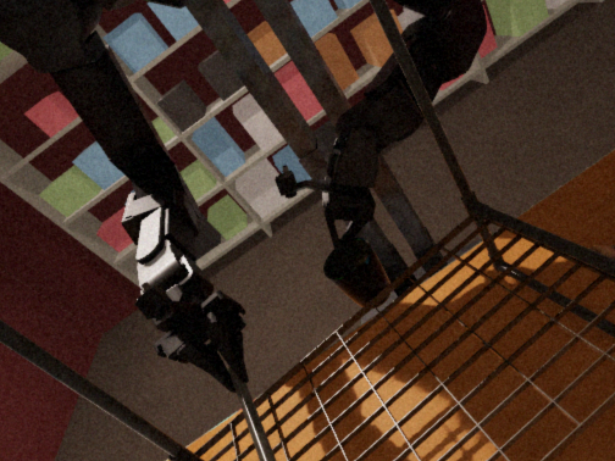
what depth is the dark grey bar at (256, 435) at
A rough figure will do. 39 centimeters
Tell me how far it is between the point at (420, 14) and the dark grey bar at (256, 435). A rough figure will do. 66 centimeters
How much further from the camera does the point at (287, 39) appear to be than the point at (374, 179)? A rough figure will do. 14 centimeters
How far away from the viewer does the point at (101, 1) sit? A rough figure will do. 56 centimeters
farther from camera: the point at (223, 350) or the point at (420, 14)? the point at (420, 14)
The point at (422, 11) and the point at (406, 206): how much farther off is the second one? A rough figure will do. 21 centimeters
